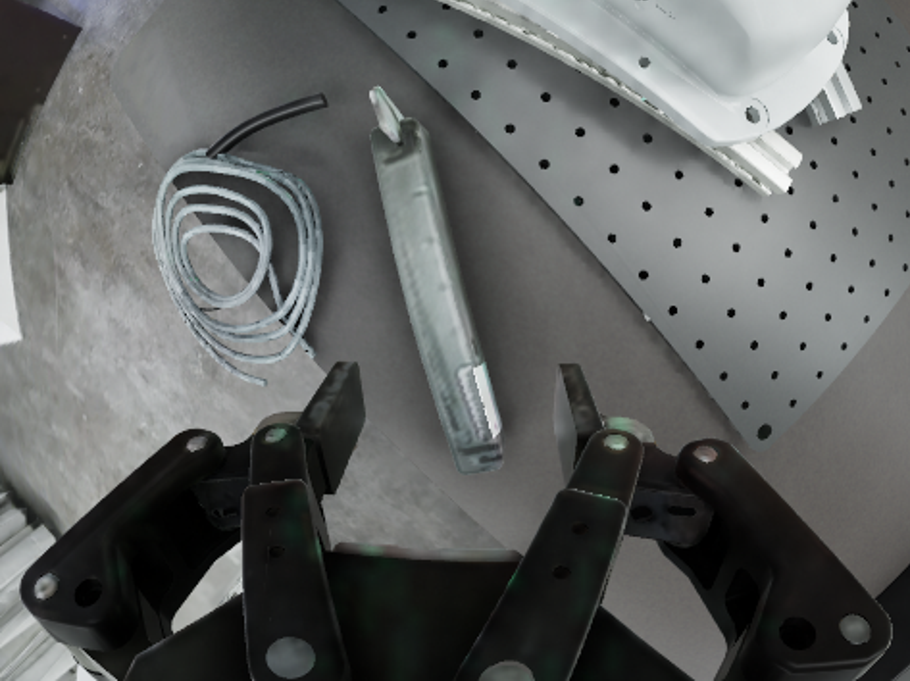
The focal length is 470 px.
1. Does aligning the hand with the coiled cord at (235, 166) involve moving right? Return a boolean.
false
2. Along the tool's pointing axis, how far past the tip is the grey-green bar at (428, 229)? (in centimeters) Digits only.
8.0
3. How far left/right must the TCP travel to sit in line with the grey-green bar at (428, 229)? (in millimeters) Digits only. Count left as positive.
18
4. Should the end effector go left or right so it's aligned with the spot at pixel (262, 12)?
left
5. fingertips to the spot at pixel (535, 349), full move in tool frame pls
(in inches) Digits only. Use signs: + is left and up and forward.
(-1.4, -1.5, 4.1)
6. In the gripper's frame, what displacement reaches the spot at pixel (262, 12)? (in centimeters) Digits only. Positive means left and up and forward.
(13.4, 16.7, 15.4)
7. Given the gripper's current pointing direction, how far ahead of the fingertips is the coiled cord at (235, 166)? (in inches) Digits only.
4.4
